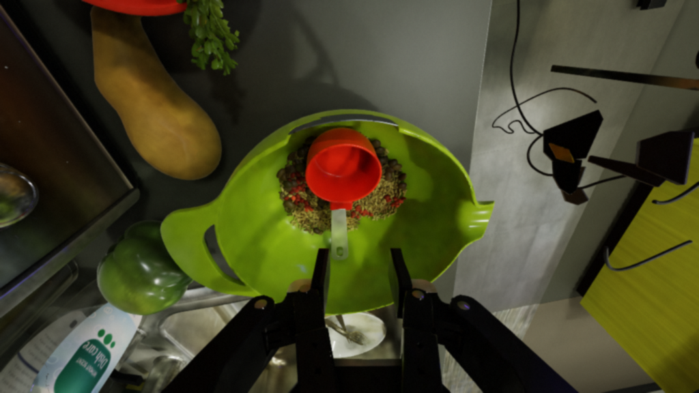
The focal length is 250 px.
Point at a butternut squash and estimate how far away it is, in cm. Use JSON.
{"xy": [162, 106], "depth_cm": 16.3}
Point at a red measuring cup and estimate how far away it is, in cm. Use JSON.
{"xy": [336, 170], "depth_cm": 23.2}
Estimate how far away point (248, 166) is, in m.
0.138
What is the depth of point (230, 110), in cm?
21.2
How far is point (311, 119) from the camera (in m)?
0.147
